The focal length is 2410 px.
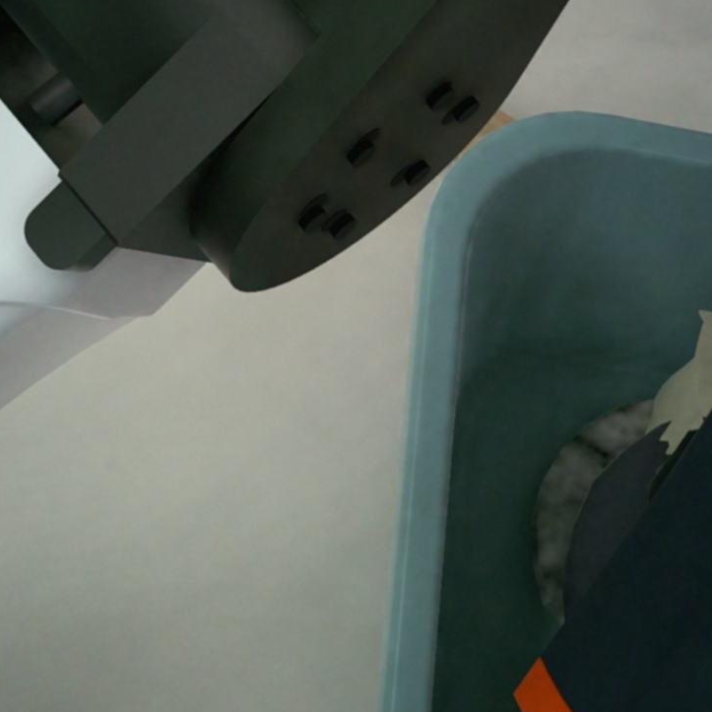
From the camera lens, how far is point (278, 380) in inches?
26.36

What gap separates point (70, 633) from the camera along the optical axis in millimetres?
627

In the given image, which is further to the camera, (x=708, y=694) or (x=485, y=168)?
(x=485, y=168)

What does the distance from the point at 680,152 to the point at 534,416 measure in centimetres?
9.6

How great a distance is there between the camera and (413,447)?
571mm

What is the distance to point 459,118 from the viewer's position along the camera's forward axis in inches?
15.20

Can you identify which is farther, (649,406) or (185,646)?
(649,406)

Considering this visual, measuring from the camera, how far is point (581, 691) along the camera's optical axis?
1.774 feet

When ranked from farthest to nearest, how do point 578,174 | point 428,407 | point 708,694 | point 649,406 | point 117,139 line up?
point 649,406 > point 578,174 > point 428,407 > point 708,694 > point 117,139

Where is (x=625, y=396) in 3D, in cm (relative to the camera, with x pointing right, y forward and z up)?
(7.7, 68.7, -1.2)

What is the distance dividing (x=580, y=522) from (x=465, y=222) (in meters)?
0.088

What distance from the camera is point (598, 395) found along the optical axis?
0.685m

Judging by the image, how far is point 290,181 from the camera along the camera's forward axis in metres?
0.358

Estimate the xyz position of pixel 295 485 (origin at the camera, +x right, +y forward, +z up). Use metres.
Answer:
(-0.016, 0.658, -0.035)

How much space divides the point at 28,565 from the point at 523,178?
164 mm

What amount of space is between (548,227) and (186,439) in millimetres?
114

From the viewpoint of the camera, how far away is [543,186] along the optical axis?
24.55 inches

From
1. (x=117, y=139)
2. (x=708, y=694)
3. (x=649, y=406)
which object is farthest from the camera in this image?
(x=649, y=406)

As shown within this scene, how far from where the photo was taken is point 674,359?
2.259 feet

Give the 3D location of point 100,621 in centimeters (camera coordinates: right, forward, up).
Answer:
(-6.7, 63.0, -7.0)

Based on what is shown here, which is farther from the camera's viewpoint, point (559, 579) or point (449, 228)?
point (559, 579)

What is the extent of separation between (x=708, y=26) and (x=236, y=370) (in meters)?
0.196

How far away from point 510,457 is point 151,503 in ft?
0.334
